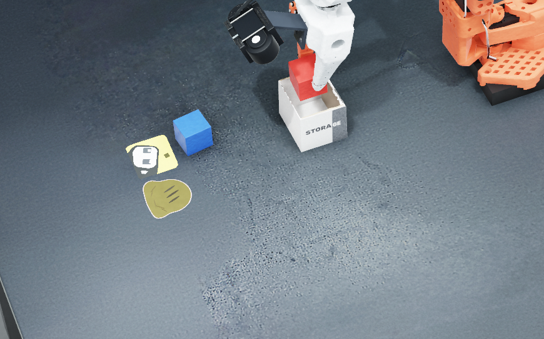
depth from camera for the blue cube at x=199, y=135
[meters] around 2.08 m
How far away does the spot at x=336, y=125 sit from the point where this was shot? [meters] around 2.08 m
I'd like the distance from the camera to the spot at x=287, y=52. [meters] around 2.18 m
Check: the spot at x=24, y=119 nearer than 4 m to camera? yes
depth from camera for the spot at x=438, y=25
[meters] around 2.19 m
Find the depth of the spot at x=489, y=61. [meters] around 2.11 m
